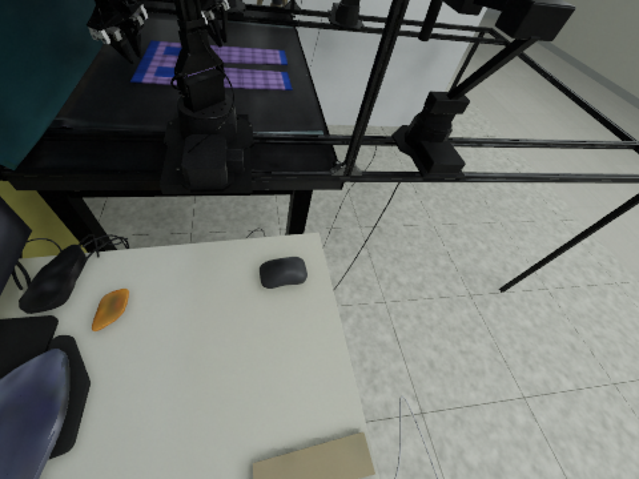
Give the depth of the flat black slab at (61, 343) relative to the camera. -> about 399 millimeters
So how far away from us is the computer mouse at (293, 268) in this picture? -> about 523 millimeters
I need the actual distance from pixel (310, 164) to the computer mouse at (293, 268), not the on-screen one. -> about 325 millimeters
nearer the camera? pixel (77, 132) or the power adapter at (65, 272) -> the power adapter at (65, 272)
From this vantage point, how far off is pixel (192, 159)? -> about 547 millimeters
What's the range from the camera to pixel (171, 129)? -> about 660 millimeters
